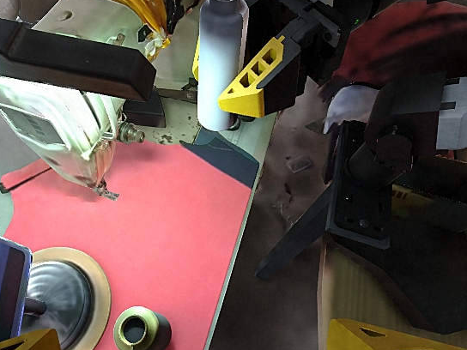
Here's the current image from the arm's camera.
- The black rectangular box at [50, 52], left or right of the fingertips, and how much?
- Left: 71mm.
- distance camera the open necked cylinder at [219, 20]
- 180mm.
- The gripper should point straight at the open necked cylinder at [219, 20]. How far must it move in each in-plane direction?
- Right: 19mm / up: 122mm.
- Figure out whether the dark thread spool at [144, 340] lies left or right of the hand.
- Left.
- How close are the fingertips to point [100, 21], distance-wise?
- 261mm.
- What's the sideways correction so the jaws line up with point [239, 187]?
- Right: 73mm.
- Would the dark thread spool at [144, 340] remain out ahead of the end effector after it moves 200mm forward? Reply YES or NO.
- NO.
